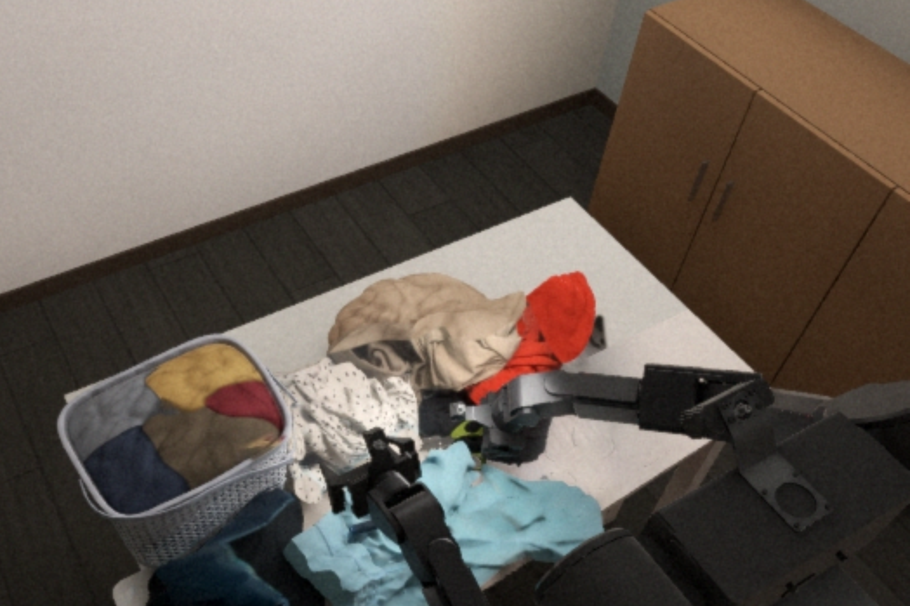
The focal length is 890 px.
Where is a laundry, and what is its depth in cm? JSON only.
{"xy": [171, 431], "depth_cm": 137.9}
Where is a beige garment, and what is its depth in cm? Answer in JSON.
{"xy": [455, 346], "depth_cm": 160.8}
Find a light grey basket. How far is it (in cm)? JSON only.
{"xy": [184, 514], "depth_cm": 138.8}
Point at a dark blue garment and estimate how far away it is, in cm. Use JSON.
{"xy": [209, 596], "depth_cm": 143.9}
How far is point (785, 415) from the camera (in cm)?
113.5
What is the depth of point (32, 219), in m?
2.662
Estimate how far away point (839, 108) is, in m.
2.241
